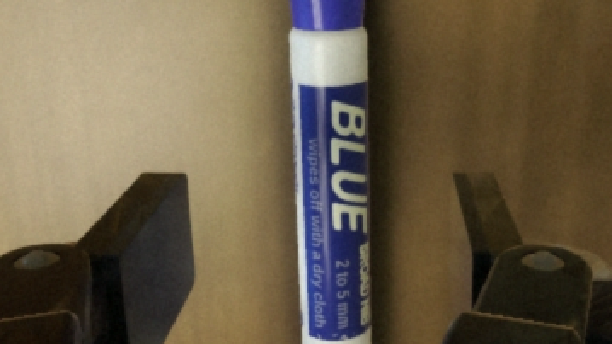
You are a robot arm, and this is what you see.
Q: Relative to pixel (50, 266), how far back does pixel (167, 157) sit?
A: 10.0 cm
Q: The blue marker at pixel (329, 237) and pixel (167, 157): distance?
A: 4.7 cm
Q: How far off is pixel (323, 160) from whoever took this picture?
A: 17.1 cm
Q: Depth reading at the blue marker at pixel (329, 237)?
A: 17.7 cm
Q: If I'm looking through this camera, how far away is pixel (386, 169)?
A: 18.9 cm
